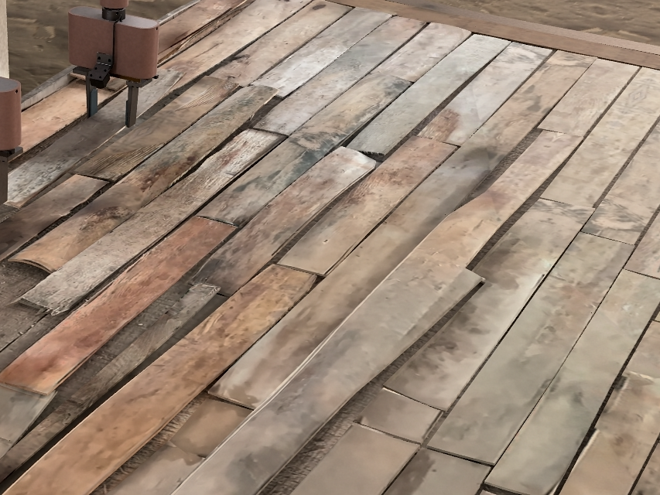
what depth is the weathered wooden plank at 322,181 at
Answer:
Approximately 2.68 m.
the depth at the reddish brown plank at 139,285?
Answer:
Approximately 2.37 m.
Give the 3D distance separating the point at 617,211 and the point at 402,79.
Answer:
Approximately 0.57 m.
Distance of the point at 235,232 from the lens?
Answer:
Approximately 2.53 m.
